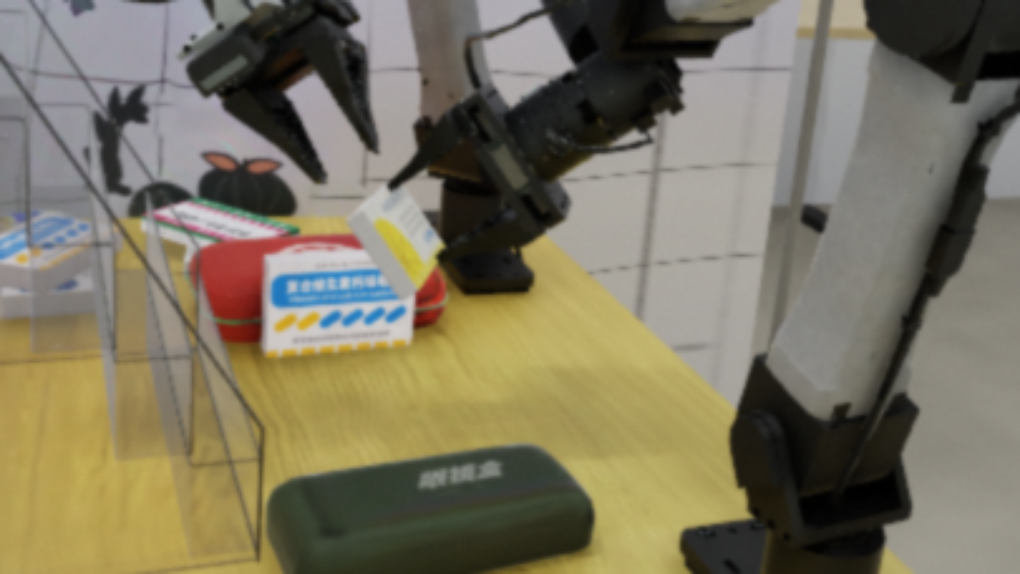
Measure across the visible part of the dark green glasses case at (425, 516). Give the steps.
Real span ≈ 18.7 cm
Opposite edges: (273, 551), (579, 482)
Apparent span = √((579 - 273)² + (551 - 482)²) = 314 px
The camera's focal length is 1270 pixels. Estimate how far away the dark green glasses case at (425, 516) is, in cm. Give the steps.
Depth = focal length · real span / apparent span = 1270 · 18.7 / 314 = 75.6 cm
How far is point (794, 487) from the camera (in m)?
0.659
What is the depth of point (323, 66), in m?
0.793
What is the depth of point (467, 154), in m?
1.169
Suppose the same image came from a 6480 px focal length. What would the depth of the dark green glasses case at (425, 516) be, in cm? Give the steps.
Depth = focal length · real span / apparent span = 6480 · 18.7 / 314 = 385.9 cm
